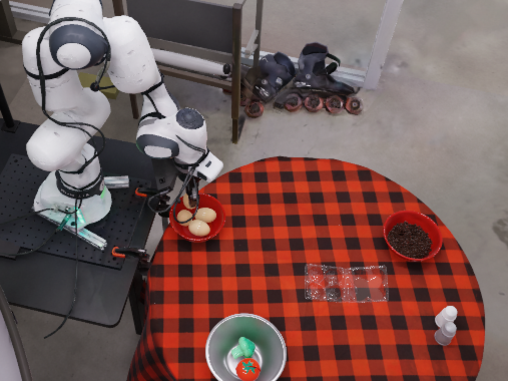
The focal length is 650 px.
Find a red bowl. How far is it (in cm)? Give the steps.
Pixel: (406, 216)
Opposite edges: (383, 236), (441, 236)
Span in the image = 441 - 383 = 58 px
Actual span ≈ 15.7 cm
Distance = focal length · actual span / span in the image = 650 · 15.7 / 58 = 175.9 cm
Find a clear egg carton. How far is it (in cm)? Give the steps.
Pixel: (318, 285)
Opposite edges: (304, 282), (387, 284)
Span in the image = √((387 - 304)² + (284 - 282)²) = 83 px
Actual span ≈ 21.8 cm
Distance = focal length · actual span / span in the image = 650 · 21.8 / 83 = 170.7 cm
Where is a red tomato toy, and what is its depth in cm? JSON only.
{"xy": [243, 372], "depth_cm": 160.2}
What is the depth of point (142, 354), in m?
1.803
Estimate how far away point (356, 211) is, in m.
1.946
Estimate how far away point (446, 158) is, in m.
2.997
